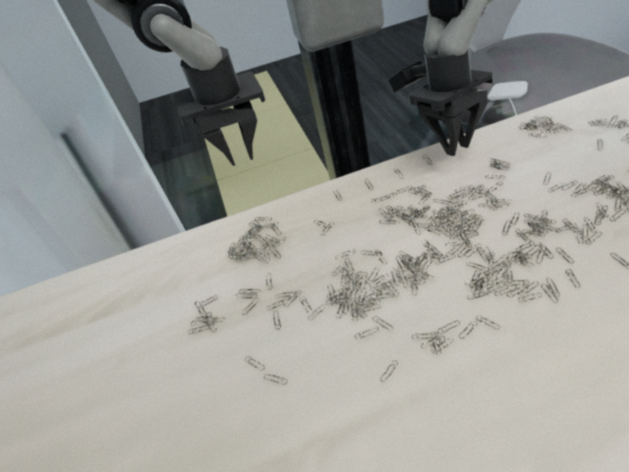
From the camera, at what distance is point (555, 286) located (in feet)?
1.72

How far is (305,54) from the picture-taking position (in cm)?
108.0

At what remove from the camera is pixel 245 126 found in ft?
1.95

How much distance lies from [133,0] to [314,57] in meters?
0.61

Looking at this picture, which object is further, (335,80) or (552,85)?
(552,85)

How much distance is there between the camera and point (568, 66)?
1285mm

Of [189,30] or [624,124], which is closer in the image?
[189,30]

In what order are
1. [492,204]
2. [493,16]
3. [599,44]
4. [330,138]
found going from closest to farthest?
[492,204] → [330,138] → [599,44] → [493,16]

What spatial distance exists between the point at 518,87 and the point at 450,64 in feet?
2.52

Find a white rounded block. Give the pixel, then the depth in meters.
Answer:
(518, 92), 1.216 meters

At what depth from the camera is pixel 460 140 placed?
68.8 cm

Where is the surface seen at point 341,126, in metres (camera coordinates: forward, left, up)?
(1.173, -0.068, 0.271)

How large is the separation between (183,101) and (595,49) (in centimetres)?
127.4

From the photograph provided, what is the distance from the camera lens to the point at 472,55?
1425 millimetres

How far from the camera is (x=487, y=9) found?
1.44m

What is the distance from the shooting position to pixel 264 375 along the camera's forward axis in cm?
52.3

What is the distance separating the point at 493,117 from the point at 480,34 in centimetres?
40.3

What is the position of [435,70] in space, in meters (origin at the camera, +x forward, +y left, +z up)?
(0.601, -0.156, 0.214)
